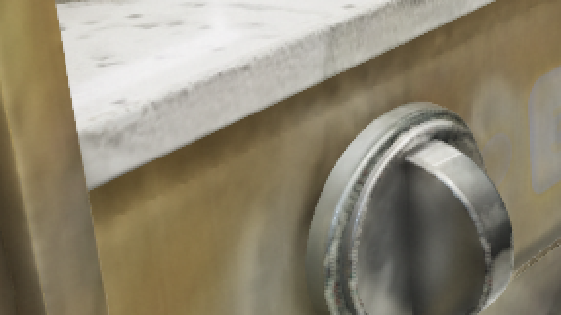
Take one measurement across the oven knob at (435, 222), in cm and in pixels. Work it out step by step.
True size ≈ 3.5 cm
Edge pixels: (346, 235), (507, 213)
Size in pixels = √((507 - 346)² + (235 - 213)²) = 162 px
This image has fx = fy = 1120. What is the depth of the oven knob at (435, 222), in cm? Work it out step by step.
Distance = focal length · true size / size in pixels = 1120 · 3.5 / 162 = 24.2 cm
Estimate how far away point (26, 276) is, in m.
0.184
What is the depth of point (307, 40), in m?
0.221
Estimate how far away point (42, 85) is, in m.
0.172
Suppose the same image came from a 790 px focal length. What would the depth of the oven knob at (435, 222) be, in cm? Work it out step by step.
Distance = focal length · true size / size in pixels = 790 · 3.5 / 162 = 17.1 cm
